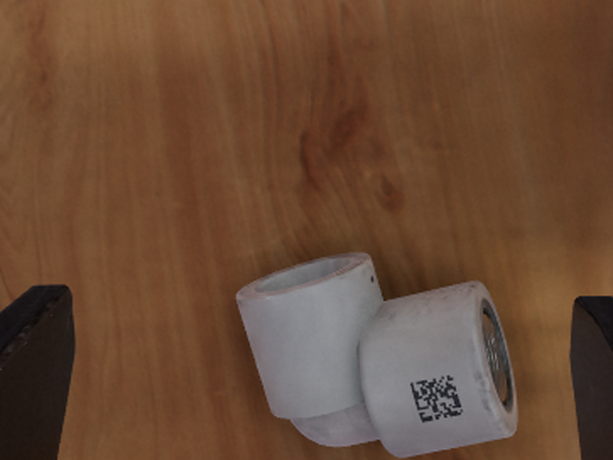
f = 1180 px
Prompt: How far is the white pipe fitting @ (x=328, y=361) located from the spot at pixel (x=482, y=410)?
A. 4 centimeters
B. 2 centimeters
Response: A. 4 centimeters

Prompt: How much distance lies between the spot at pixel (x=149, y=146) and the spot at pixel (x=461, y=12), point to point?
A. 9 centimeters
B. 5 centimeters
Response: A. 9 centimeters

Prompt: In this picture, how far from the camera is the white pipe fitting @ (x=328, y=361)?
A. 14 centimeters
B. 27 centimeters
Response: B. 27 centimeters

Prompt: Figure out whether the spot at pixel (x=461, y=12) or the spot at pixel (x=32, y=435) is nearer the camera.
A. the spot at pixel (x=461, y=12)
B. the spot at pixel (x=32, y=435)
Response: B. the spot at pixel (x=32, y=435)

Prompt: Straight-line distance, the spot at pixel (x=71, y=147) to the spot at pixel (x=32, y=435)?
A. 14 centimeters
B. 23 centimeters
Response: A. 14 centimeters

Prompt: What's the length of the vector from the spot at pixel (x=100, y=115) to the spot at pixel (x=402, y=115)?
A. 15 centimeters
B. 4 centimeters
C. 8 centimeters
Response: C. 8 centimeters

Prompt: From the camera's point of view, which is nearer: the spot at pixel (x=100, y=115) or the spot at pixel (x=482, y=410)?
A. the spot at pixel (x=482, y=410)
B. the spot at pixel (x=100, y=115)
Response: A. the spot at pixel (x=482, y=410)

